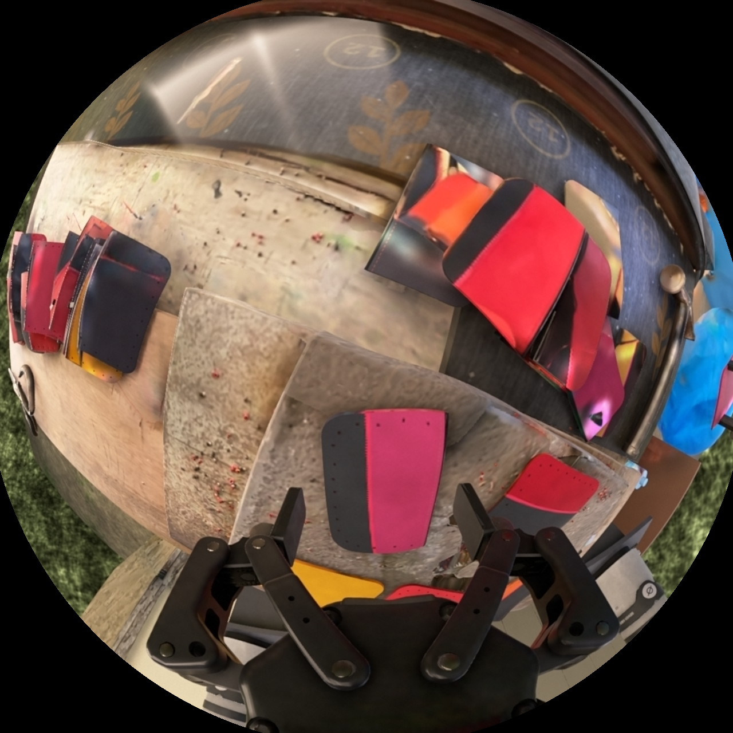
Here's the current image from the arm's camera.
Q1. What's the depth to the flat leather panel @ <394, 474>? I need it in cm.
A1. I'd estimate 14.2cm.

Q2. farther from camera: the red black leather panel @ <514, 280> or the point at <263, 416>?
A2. The point at <263, 416> is more distant.

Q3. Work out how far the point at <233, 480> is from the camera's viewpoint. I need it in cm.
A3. It's roughly 18.3cm from the lens.

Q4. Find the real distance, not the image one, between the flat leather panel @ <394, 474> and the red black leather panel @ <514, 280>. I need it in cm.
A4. The distance is about 12.9cm.

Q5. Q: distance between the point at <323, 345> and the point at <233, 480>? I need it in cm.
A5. ~14.6cm

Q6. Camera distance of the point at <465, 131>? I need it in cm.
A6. It's about 13.9cm away.

